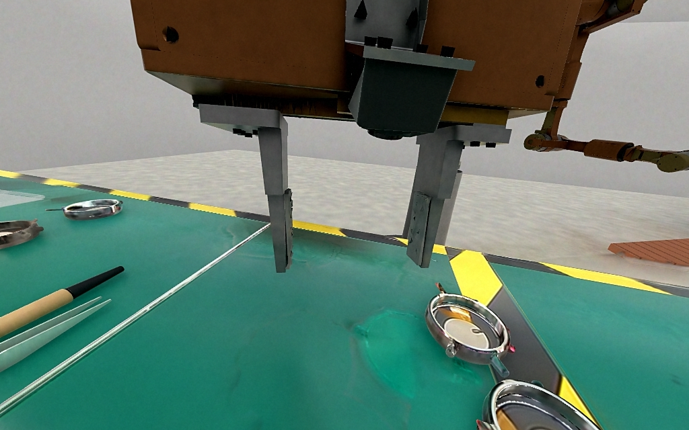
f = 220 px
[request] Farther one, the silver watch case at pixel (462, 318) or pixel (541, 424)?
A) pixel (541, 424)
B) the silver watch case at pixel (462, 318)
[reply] B
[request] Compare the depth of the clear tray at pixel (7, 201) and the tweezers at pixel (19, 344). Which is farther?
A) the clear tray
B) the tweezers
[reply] A
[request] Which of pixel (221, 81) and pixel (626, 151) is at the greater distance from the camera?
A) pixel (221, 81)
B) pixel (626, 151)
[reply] B
